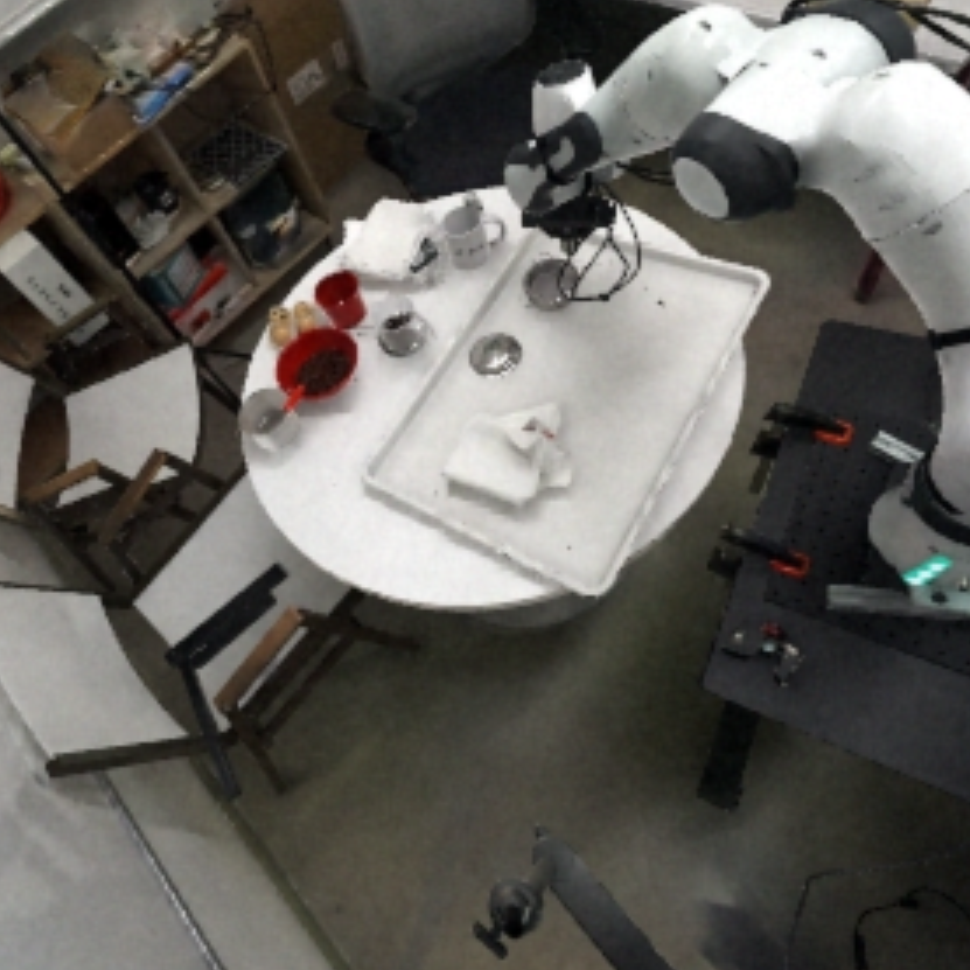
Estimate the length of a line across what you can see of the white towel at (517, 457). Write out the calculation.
True span ≈ 19.6 cm
Edge pixels: (441, 469), (563, 451)
Span in the image = √((563 − 441)² + (469 − 451)²) = 123 px
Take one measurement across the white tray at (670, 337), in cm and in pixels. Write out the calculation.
True span ≈ 44.7 cm
Edge pixels: (462, 324), (685, 441)
Span in the image = √((685 − 462)² + (441 − 324)²) = 252 px
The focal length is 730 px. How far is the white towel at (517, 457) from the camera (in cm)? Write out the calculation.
Distance from the camera = focal length × true span / span in the image = 730 × 19.6 / 123 = 116.3 cm
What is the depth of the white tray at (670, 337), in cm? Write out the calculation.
Distance from the camera = focal length × true span / span in the image = 730 × 44.7 / 252 = 129.5 cm
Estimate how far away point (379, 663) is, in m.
1.826
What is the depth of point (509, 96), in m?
1.971
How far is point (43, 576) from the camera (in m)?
2.002
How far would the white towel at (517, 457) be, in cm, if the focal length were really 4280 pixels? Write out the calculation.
Distance from the camera = focal length × true span / span in the image = 4280 × 19.6 / 123 = 682.0 cm
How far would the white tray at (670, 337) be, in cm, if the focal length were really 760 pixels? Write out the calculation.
Distance from the camera = focal length × true span / span in the image = 760 × 44.7 / 252 = 134.8 cm
